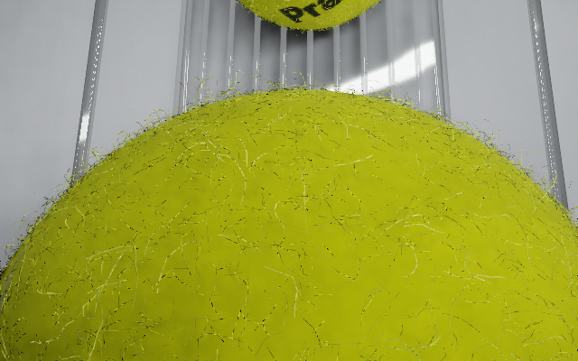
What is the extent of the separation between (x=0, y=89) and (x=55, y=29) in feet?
0.096

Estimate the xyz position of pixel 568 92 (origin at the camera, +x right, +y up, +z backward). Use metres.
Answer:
(0.097, 0.030, -0.198)

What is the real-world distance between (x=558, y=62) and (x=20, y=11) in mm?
196

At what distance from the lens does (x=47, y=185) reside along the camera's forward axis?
192mm

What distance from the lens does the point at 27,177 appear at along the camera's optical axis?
193 mm

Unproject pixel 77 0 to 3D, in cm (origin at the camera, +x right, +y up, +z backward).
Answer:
(-7.9, 6.7, -21.2)

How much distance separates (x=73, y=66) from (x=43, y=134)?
2.7cm

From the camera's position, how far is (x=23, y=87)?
0.666 feet

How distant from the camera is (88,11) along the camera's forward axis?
211 millimetres

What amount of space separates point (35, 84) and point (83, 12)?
0.106ft

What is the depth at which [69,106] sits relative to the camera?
0.657 ft

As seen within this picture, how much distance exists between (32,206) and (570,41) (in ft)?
0.641

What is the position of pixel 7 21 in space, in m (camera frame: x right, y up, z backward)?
(-0.104, 0.059, -0.211)

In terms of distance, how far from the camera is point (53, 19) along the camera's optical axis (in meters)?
0.210

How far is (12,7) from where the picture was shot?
8.36 inches

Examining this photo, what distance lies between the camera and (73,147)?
196mm

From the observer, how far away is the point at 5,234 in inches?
7.40
